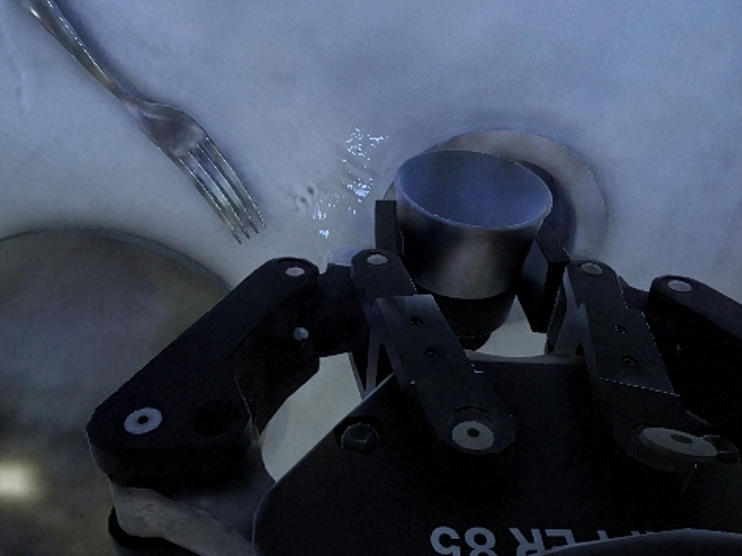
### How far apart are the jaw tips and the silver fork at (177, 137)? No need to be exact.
Distance from the claw tips to the silver fork at (177, 137) is estimated at 14 centimetres.

